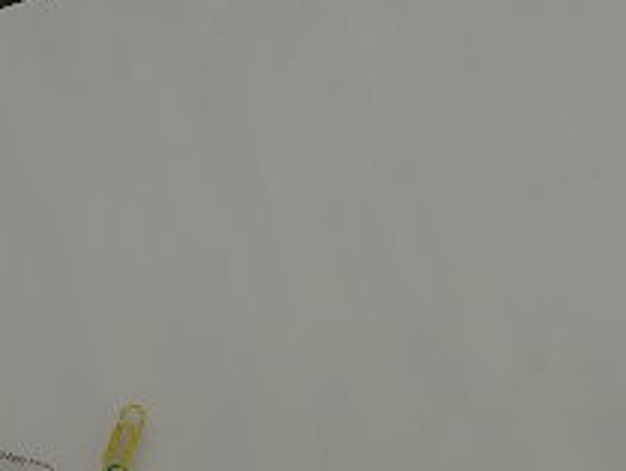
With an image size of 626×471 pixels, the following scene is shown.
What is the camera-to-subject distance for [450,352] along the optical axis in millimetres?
697

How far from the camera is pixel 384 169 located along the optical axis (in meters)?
0.709

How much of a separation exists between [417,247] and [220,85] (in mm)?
79

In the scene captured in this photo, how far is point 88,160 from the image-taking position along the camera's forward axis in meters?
0.728

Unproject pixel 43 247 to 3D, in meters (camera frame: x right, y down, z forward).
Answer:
(-0.082, 0.004, 0.726)

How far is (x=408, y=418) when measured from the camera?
0.697 metres

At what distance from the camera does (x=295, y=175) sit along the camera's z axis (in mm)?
714

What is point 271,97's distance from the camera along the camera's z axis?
71.9 cm

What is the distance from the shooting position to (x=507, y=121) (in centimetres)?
70.4

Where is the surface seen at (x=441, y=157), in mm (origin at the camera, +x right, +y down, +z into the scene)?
(38, -23, 706)

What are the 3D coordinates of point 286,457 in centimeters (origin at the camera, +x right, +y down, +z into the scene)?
(-0.8, 6.6, 70.2)

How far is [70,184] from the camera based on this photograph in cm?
72.8

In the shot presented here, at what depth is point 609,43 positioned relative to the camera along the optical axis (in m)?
0.702

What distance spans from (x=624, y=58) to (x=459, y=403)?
0.372 feet
